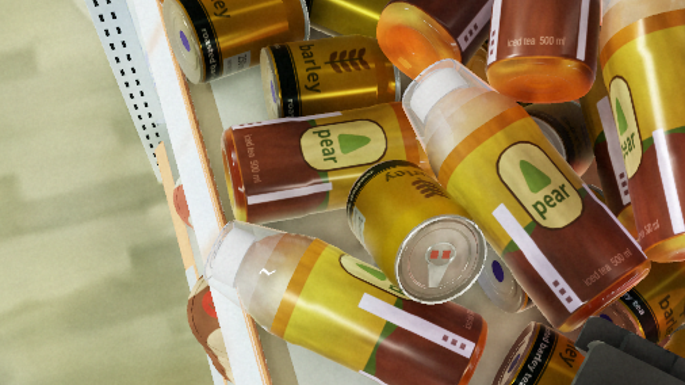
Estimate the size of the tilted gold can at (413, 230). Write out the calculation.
True size ~ 10.6 cm
Endpoints: (359, 176), (469, 286)
Apparent size = sqrt((469 - 359)**2 + (286 - 176)**2) = 156 px
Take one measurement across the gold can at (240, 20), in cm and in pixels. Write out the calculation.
True size ~ 11.0 cm
Endpoints: (170, 44), (304, 0)
Apparent size = sqrt((304 - 170)**2 + (44 - 0)**2) = 141 px
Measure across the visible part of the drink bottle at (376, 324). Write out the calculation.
True size ~ 18.5 cm
Endpoints: (211, 247), (474, 371)
Apparent size = sqrt((474 - 211)**2 + (371 - 247)**2) = 291 px
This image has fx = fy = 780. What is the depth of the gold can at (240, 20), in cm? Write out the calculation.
Distance = focal length * true size / apparent size = 780 * 11.0 / 141 = 60.9 cm
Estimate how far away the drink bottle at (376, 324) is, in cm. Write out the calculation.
Distance = focal length * true size / apparent size = 780 * 18.5 / 291 = 49.6 cm
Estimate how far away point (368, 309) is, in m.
0.49
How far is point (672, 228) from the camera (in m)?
0.42
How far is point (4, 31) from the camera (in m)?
1.71
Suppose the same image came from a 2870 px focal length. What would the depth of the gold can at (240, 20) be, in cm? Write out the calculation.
Distance = focal length * true size / apparent size = 2870 * 11.0 / 141 = 223.9 cm
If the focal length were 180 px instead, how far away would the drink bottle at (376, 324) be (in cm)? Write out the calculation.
Distance = focal length * true size / apparent size = 180 * 18.5 / 291 = 11.4 cm
